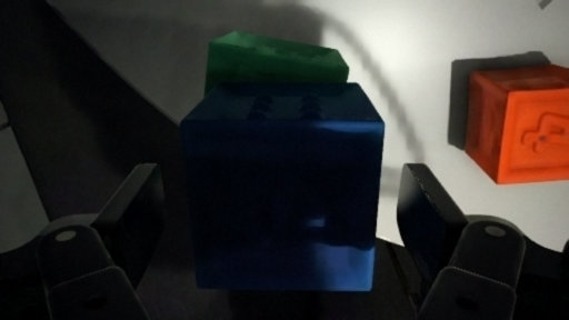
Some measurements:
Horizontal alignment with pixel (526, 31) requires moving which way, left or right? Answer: right
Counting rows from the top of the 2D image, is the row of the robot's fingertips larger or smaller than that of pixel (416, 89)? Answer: larger
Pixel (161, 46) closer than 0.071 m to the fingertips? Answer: no
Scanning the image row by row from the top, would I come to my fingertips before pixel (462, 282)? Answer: yes
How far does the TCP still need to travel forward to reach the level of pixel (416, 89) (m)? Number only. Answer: 0.136
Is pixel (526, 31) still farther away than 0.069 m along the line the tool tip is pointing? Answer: yes
